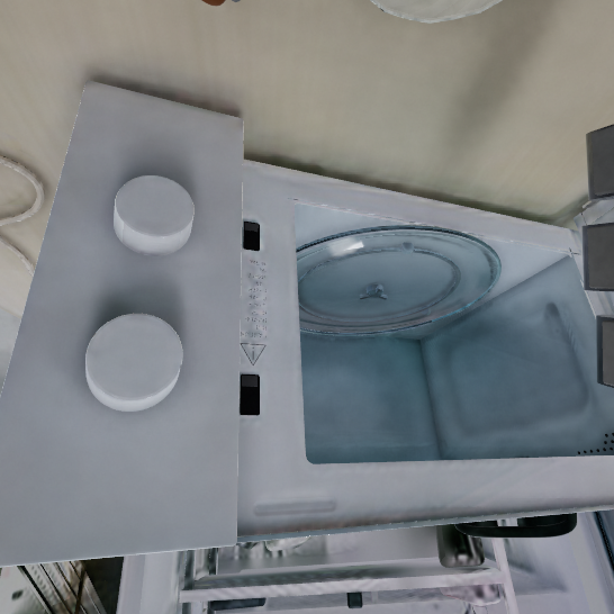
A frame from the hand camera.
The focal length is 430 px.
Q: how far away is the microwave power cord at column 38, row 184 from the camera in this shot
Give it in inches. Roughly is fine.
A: 13 inches
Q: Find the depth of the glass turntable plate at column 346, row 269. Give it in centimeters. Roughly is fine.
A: 39 centimeters
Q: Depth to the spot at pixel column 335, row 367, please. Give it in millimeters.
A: 561 millimeters
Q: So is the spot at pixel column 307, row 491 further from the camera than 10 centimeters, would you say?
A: yes
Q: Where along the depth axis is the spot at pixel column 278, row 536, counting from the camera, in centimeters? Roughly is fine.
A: 22 centimeters
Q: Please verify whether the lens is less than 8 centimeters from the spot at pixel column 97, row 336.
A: no
